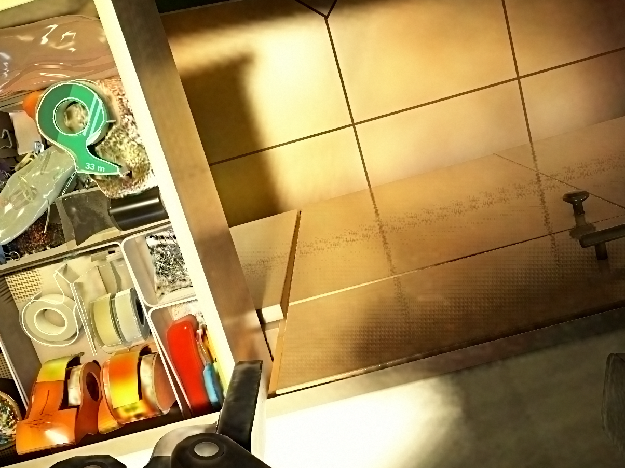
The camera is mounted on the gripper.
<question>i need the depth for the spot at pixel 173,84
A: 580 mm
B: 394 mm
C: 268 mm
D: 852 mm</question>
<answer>A</answer>
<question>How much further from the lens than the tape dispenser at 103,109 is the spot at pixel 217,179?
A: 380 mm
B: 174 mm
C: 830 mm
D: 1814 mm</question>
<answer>C</answer>
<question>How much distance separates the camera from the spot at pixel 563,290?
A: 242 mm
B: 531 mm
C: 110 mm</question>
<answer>B</answer>
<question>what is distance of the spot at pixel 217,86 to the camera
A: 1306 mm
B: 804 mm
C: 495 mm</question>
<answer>A</answer>
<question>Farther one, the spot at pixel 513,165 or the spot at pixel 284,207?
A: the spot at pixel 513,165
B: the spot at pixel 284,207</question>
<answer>B</answer>
